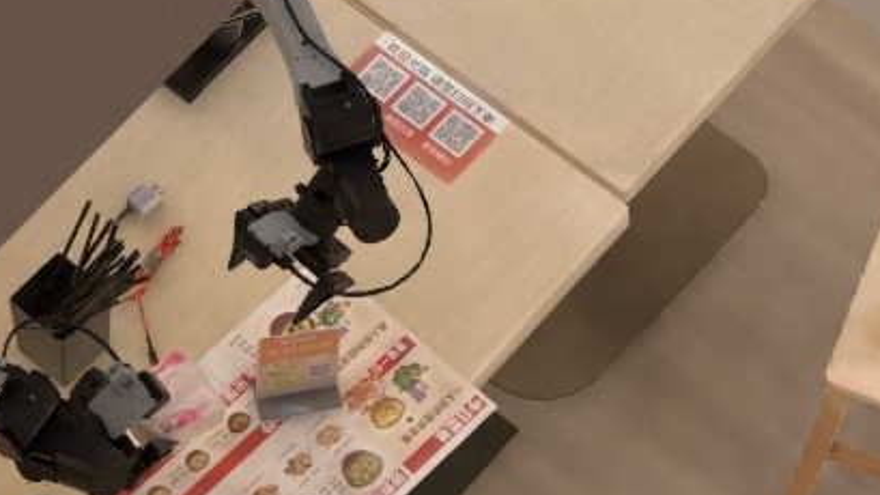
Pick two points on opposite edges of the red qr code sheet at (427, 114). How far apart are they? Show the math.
Real size ≈ 20.1 cm
Opposite edges: (355, 60), (479, 153)
Size in the image = √((479 − 355)² + (153 − 60)²) = 155 px
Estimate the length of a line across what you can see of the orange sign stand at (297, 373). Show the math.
Real size ≈ 10.3 cm
Opposite edges: (252, 381), (337, 367)
Size in the image = √((337 − 252)² + (381 − 367)²) = 86 px
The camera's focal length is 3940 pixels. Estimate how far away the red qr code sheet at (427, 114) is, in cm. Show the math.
Distance = focal length × real size ÷ size in the image = 3940 × 20.1 ÷ 155 = 510.9 cm
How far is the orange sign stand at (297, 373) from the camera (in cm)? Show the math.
Distance = focal length × real size ÷ size in the image = 3940 × 10.3 ÷ 86 = 471.9 cm
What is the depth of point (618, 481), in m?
5.474
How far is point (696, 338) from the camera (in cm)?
558.7
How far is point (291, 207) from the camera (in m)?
4.483
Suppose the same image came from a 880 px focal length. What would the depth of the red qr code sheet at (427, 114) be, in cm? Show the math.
Distance = focal length × real size ÷ size in the image = 880 × 20.1 ÷ 155 = 114.1 cm
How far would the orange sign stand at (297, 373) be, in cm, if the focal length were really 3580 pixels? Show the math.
Distance = focal length × real size ÷ size in the image = 3580 × 10.3 ÷ 86 = 428.8 cm
